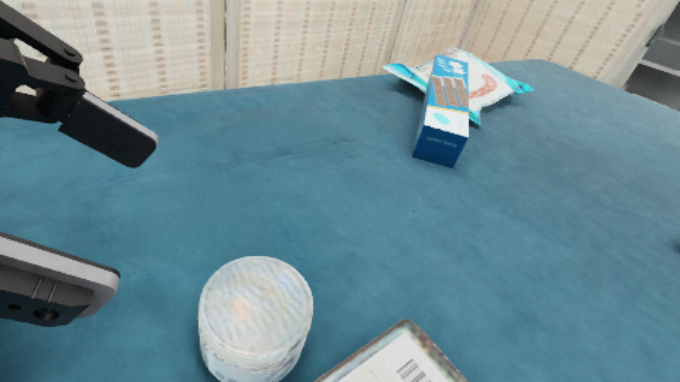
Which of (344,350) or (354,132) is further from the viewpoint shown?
(354,132)

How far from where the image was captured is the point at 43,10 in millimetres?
334

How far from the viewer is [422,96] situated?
0.571 m

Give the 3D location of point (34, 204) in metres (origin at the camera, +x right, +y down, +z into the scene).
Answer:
(-0.225, 0.010, 0.238)

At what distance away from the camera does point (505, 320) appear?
262 millimetres

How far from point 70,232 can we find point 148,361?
0.376ft

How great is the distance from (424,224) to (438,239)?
1.9 cm

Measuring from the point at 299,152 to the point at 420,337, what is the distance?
232 mm

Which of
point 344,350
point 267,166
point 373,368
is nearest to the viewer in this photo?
point 373,368

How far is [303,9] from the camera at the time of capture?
0.599m

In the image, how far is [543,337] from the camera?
25.9cm

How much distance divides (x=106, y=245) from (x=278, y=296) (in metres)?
0.134

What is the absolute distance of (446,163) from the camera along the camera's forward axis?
0.407 meters

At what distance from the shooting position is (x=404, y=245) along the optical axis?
0.296m

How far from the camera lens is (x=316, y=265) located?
0.258 metres

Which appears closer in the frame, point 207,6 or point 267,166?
point 267,166

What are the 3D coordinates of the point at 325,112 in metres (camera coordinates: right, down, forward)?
(-0.021, -0.105, 0.452)

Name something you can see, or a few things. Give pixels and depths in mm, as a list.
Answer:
- round jar (284, 367): 179 mm
- blue cookie box (437, 145): 394 mm
